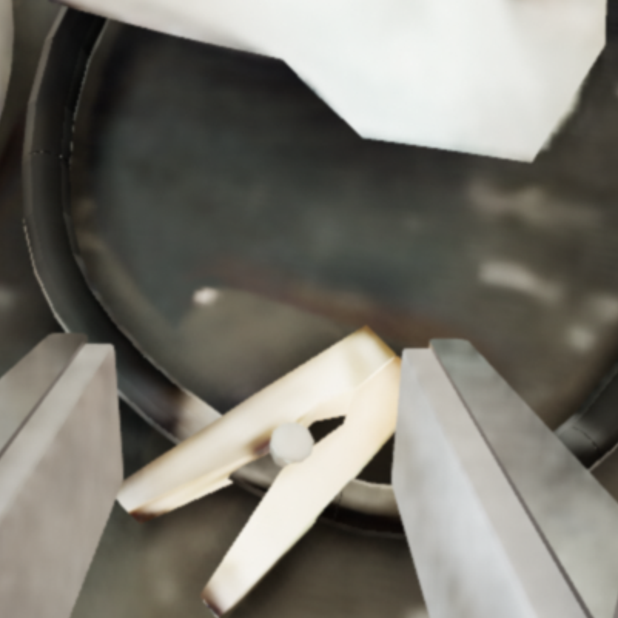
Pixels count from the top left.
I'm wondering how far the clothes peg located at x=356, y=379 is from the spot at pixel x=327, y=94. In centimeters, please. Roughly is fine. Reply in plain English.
It comes to 4 cm.

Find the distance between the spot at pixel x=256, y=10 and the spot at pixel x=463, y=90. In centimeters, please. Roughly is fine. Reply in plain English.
Best guess: 3 cm.

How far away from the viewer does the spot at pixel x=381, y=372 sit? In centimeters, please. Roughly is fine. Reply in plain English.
The spot at pixel x=381, y=372 sits about 10 cm away.

